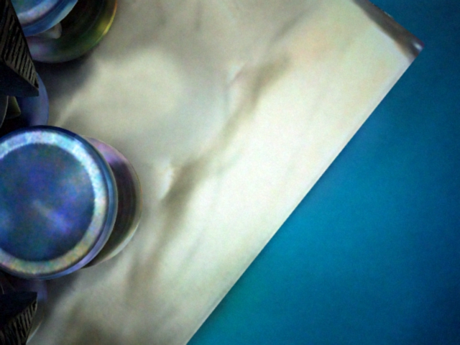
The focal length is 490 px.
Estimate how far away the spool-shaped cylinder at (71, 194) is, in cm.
19.1
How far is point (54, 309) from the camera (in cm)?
23.5
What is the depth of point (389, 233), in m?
0.312
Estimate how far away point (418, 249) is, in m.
0.310
